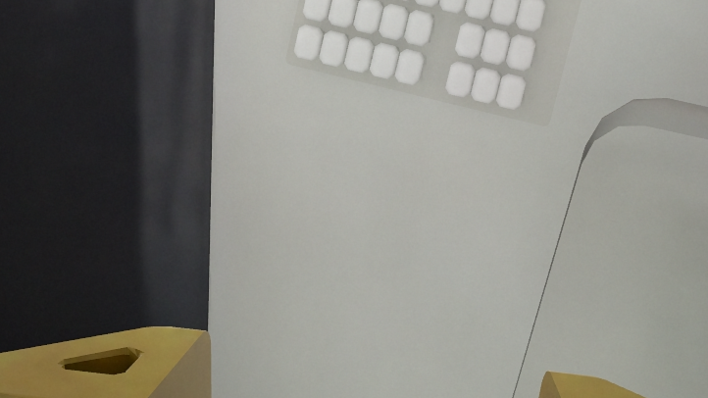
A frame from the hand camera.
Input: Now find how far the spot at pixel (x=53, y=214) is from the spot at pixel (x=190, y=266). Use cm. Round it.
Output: 4
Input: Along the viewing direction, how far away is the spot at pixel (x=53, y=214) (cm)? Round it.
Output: 31
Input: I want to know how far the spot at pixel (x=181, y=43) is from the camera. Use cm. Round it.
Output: 30
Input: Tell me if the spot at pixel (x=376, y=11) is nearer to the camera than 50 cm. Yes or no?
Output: yes
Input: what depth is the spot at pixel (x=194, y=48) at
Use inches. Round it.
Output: 12
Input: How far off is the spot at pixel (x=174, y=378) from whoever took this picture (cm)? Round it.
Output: 9
